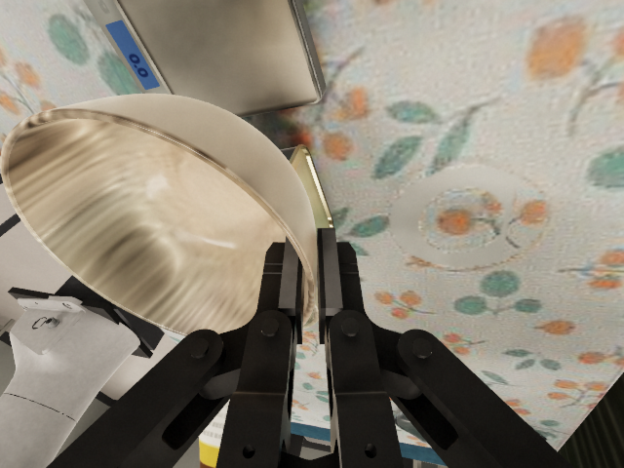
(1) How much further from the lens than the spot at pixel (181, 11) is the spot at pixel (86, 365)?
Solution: 13.0 in
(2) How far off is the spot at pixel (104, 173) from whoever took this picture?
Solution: 5.8 in
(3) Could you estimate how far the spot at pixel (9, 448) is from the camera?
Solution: 16.7 in
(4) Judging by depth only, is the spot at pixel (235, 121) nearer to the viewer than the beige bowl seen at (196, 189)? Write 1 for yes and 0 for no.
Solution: 1
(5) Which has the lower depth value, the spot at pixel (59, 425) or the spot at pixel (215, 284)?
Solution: the spot at pixel (215, 284)
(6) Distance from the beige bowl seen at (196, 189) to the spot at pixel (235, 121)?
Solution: 2.7 in
